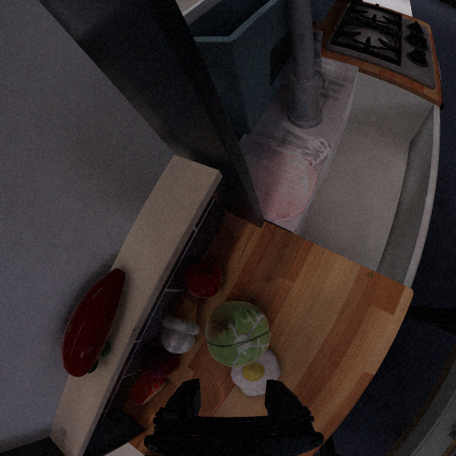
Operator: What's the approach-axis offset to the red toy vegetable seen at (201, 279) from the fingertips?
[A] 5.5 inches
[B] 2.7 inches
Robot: [B]
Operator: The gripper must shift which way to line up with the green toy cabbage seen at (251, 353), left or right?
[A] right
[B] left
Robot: [A]
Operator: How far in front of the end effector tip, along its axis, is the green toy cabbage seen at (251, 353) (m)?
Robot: 0.028 metres
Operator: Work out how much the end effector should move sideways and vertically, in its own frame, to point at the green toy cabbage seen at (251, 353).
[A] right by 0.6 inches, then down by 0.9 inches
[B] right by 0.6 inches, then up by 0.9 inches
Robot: [B]
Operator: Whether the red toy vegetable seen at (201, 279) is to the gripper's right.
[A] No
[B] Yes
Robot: [A]
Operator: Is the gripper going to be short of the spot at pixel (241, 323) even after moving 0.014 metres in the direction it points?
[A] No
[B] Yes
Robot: [B]
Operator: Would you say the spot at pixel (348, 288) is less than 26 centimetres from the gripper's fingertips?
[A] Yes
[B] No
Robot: [A]
